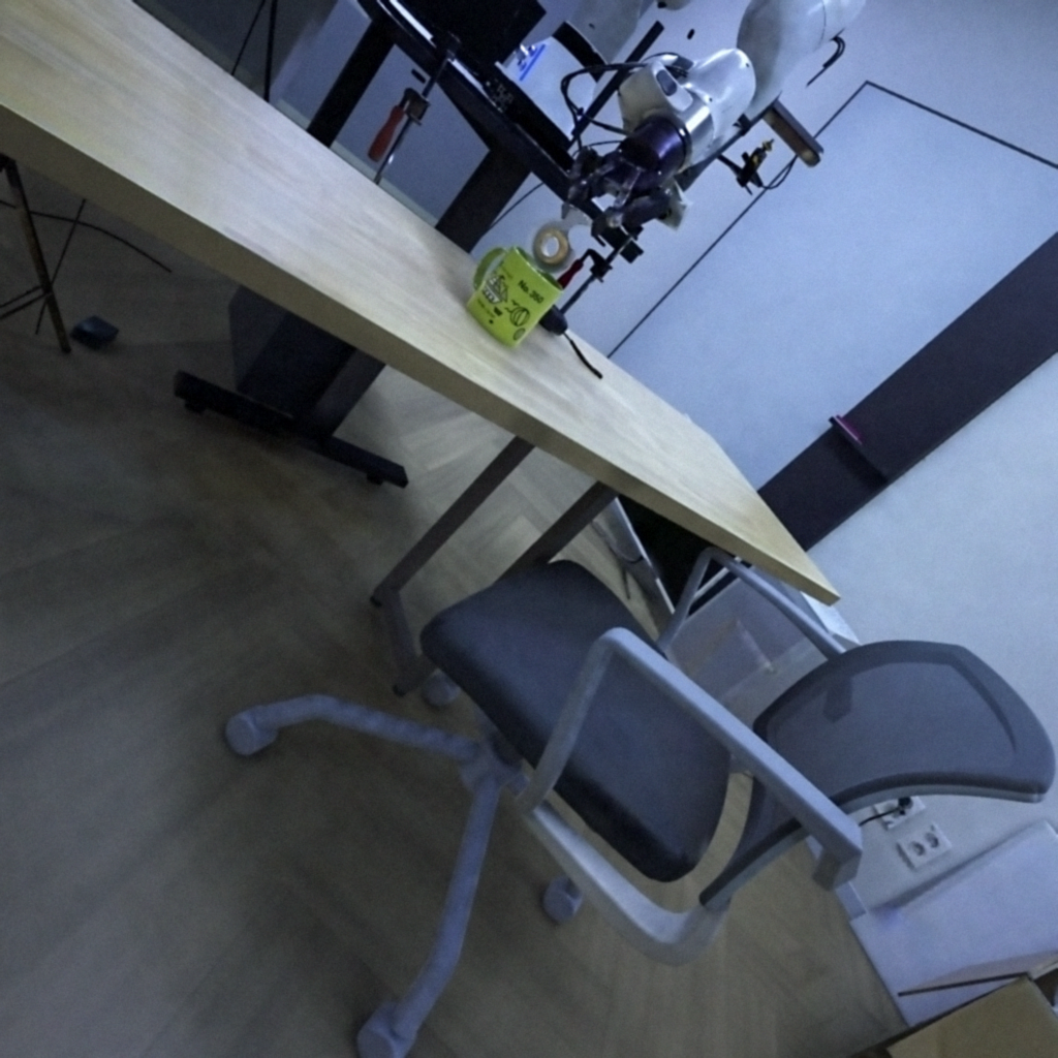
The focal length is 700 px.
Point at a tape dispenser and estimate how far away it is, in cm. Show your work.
Pixel: (534, 234)
Opposite edges: (538, 270), (572, 206)
Apparent size = sqrt((572 - 538)**2 + (270 - 206)**2) = 72 px
Real size ~ 8.6 cm
Distance from the camera = focal length * real size / apparent size = 700 * 8.6 / 72 = 83.6 cm
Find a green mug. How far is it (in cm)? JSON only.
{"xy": [526, 286], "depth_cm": 85.9}
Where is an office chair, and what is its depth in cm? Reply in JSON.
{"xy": [644, 790], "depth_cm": 83.0}
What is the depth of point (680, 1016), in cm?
128.4
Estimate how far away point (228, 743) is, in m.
1.031
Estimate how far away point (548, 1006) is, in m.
1.100
